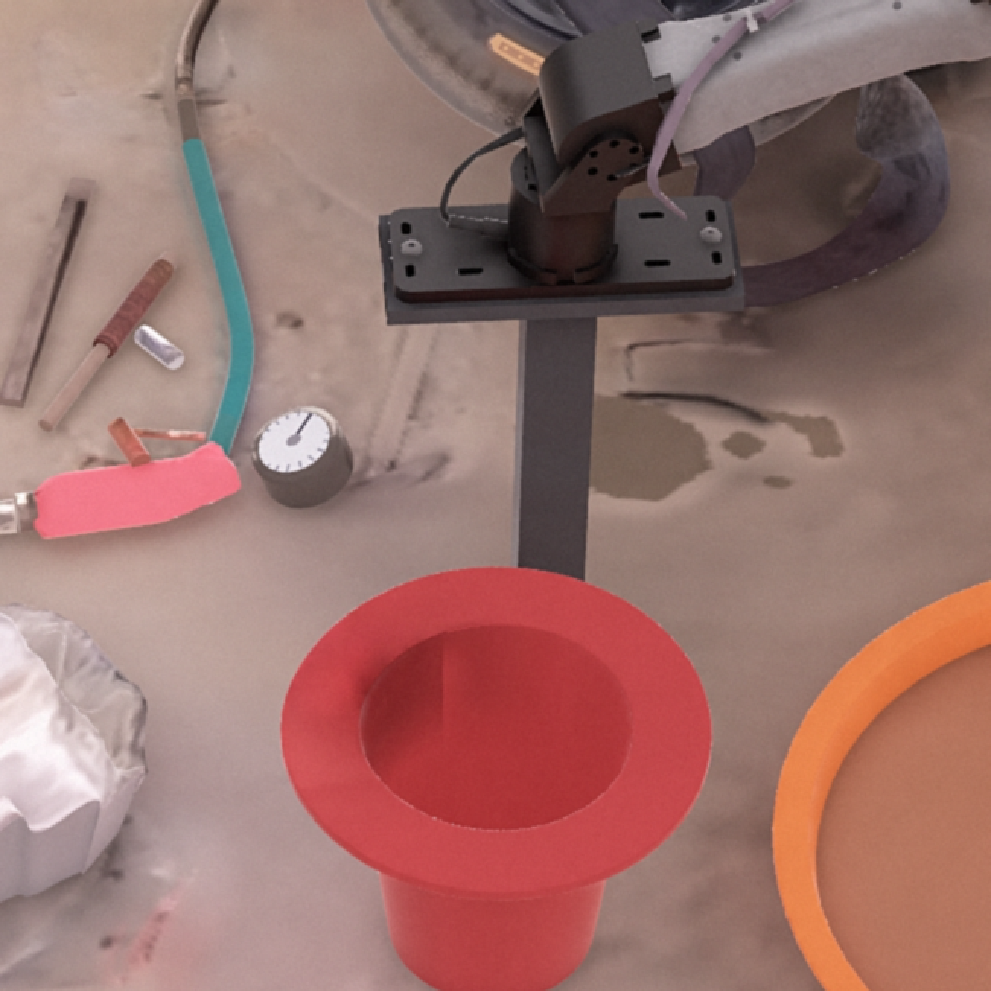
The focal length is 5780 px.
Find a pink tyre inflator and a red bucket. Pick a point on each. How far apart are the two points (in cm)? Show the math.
Pink tyre inflator: pixel (114, 487), depth ≈ 371.4 cm
Red bucket: pixel (544, 717), depth ≈ 346.2 cm
Gap in the image plane ≈ 29.7 cm
Depth gap = 371.4 - 346.2 = 25.2 cm
Total distance = sqrt(gap in the image plane^2 + depth gap^2) = sqrt(29.7^2 + 25.2^2) = 39.0 cm
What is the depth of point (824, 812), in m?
3.523
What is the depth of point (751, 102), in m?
3.301
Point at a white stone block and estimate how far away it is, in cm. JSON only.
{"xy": [14, 761], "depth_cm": 347.2}
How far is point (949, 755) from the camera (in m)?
3.551
